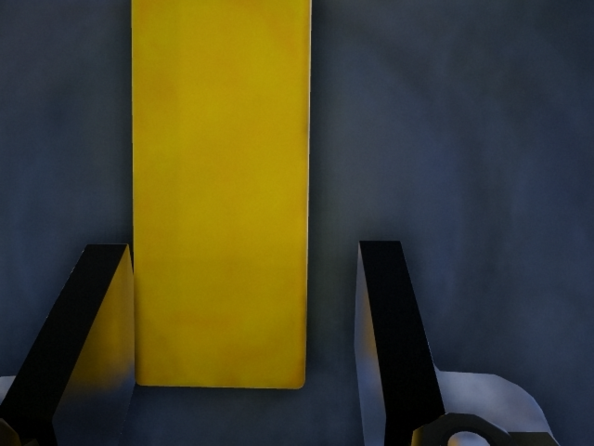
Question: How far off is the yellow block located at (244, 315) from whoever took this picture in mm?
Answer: About 98 millimetres

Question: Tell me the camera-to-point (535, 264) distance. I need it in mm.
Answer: About 119 millimetres

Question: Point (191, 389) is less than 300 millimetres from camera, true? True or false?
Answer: True

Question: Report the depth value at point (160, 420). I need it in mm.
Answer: About 125 millimetres

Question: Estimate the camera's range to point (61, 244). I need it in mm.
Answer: About 125 millimetres

